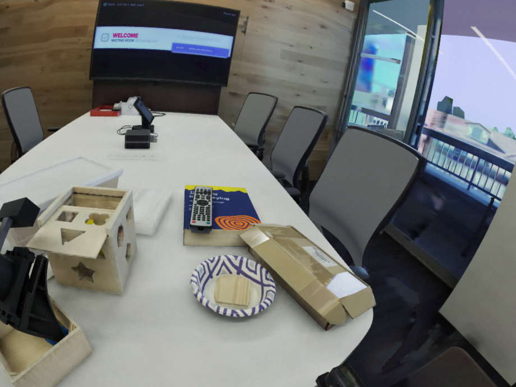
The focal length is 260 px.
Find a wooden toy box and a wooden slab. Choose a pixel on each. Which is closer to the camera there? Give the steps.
Wooden toy box: at (65, 259), depth ≈ 33.8 cm
Wooden slab: at (239, 287), depth ≈ 46.2 cm
Compare the depths: 33.8 < 46.2
Closer to the camera: wooden toy box
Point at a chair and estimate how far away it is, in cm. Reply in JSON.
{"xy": [357, 184], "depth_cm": 102.5}
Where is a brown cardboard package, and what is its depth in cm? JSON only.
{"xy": [294, 269], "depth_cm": 44.8}
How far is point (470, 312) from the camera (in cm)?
119.6
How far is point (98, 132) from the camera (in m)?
1.28
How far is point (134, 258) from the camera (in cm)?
48.3
